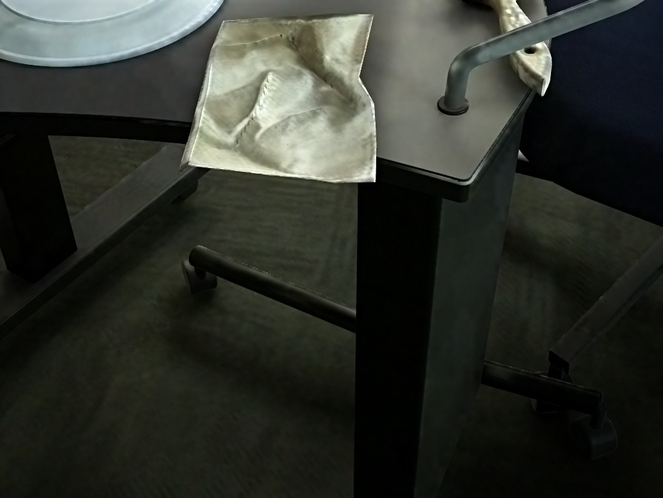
Question: From where this photo was taken, how far away is the crumpled beige paper at (294,96)? Reply in plain English.
Answer: 0.59 m.

Question: the spot at (591,139) or the table at (403,247) nearer to camera
Reply in plain English.
Answer: The table at (403,247) is in front.

Question: How far away does the spot at (505,303) sit from the point where this was shot? Reply in plain English.
Answer: It's roughly 1.40 m from the lens.

Question: Which of the spot at (475,414) and the spot at (511,254) is at the front, depth-wise? Reply in plain English.
Answer: The closer one is the spot at (475,414).

Question: farther from camera: the spot at (489,93) or the spot at (14,322)? Reply in plain English.
Answer: The spot at (14,322), I'd say.

Question: Estimate depth: the spot at (351,289). Reply in plain English.
Answer: Approximately 1.43 m.

